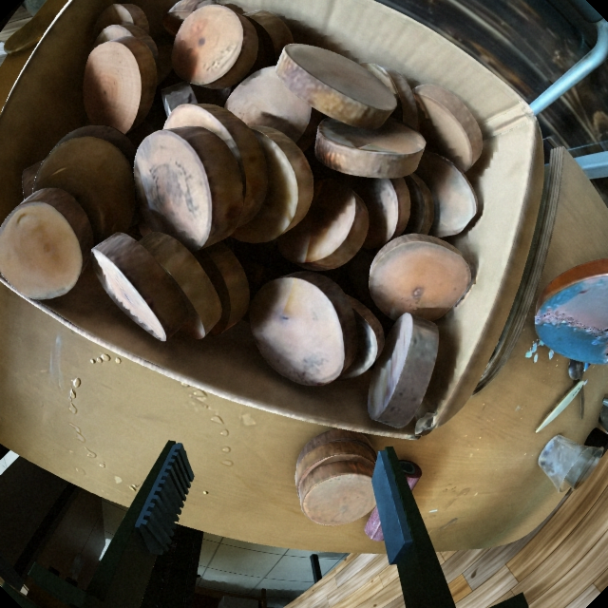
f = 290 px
(1) Compute the depth difference, the orange wooden disc at pixel 434,287 minus the spotted wooden disc at pixel 207,200. [mm] Digits only.
Solution: 57
(2) distance camera the thick wooden disc at pixel 409,349
[mm] Digits only.
Solution: 150
(3) Tell me the distance from the camera to pixel 129,489. [mm] Digits only.
Solution: 232
(4) camera to pixel 162,47 longer than camera to pixel 85,434? Return a boolean.
Solution: False
(5) How much distance separates the camera from pixel 485,135 (mm)? Digits only.
Solution: 181
(6) What depth does the camera see pixel 595,355 at (mm)? Digits only.
Solution: 205
(7) How far is pixel 116,94 from where the picture was taken (mm)? Digits only.
Solution: 136
(8) Guess how far pixel 191,71 is from the lens. [mm] Digits only.
Solution: 142
